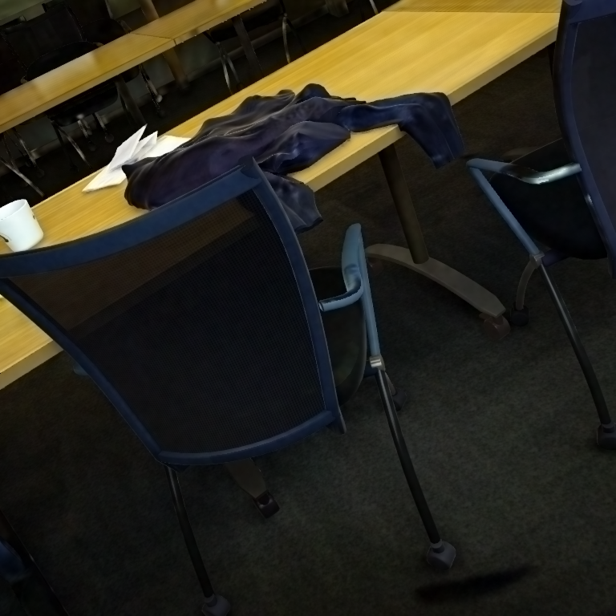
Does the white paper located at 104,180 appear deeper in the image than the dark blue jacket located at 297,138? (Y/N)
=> Y
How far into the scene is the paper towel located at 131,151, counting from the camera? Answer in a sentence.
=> The depth is 1.76 m.
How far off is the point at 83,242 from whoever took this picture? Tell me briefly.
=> Approximately 0.91 m.
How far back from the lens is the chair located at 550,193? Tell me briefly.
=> Roughly 1.46 m from the viewpoint.
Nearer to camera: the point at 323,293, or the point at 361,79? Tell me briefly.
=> Closer: the point at 323,293
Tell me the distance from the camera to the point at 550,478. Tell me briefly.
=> Roughly 1.48 m from the viewpoint.
